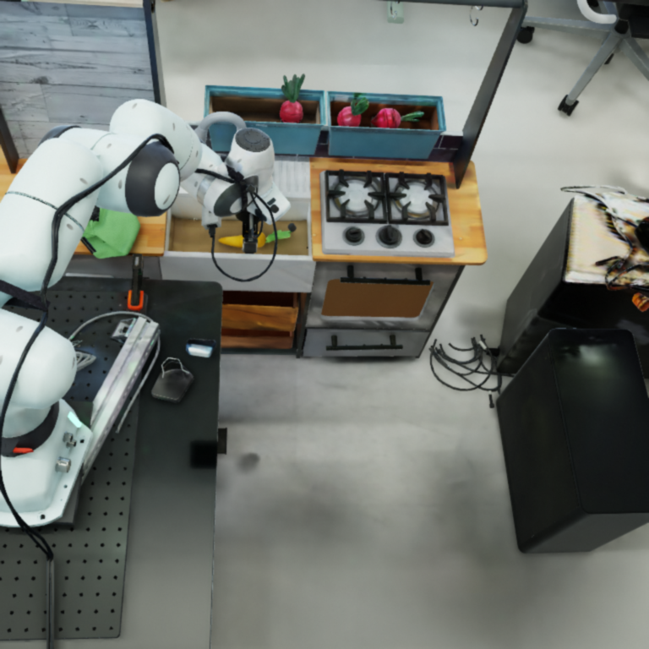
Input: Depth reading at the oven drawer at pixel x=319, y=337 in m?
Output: 2.12 metres.
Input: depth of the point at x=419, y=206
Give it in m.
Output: 1.81 metres.
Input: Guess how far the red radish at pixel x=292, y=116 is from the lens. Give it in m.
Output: 1.72 metres.
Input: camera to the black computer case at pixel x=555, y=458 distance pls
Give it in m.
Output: 1.82 metres.
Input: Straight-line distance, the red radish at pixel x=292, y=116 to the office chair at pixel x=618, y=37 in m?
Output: 1.61 metres.
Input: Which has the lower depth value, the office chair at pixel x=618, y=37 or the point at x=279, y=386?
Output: The point at x=279, y=386.
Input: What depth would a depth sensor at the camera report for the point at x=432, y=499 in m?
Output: 2.11 metres.
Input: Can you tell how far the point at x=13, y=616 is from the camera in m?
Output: 1.22 metres.
